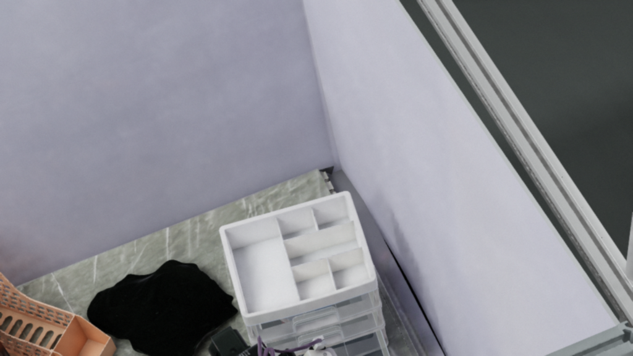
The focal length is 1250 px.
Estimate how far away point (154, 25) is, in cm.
208.9
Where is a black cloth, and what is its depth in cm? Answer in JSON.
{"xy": [154, 320], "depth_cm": 232.5}
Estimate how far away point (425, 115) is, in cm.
165.1
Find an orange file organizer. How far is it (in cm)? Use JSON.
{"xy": [80, 334], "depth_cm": 231.3}
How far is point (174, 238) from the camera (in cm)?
246.2
